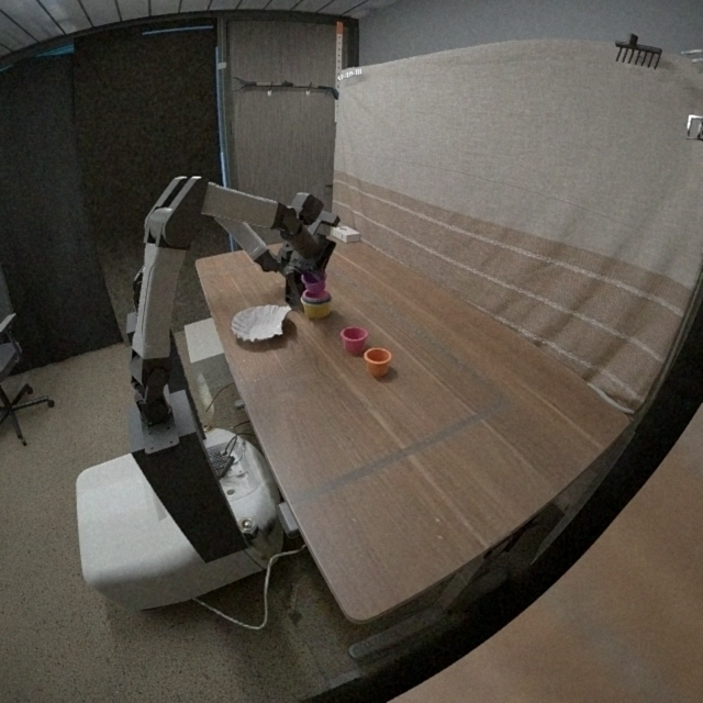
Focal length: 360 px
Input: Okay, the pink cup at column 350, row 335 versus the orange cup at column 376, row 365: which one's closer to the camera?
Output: It looks like the orange cup is nearer.
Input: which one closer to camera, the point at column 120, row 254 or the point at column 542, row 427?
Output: The point at column 542, row 427, by the look of it.
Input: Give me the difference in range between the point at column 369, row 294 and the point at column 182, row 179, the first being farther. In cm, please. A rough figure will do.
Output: The point at column 369, row 294 sits 59 centimeters further back.
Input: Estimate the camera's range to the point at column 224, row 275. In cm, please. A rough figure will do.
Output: 127 centimeters or so.
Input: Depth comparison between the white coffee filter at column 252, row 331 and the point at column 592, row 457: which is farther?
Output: I'd go with the white coffee filter at column 252, row 331.
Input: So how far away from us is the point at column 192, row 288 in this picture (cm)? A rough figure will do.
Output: Its depth is about 251 centimeters.
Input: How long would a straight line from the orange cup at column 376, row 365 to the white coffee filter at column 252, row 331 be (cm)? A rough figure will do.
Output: Straight line: 37 centimeters.
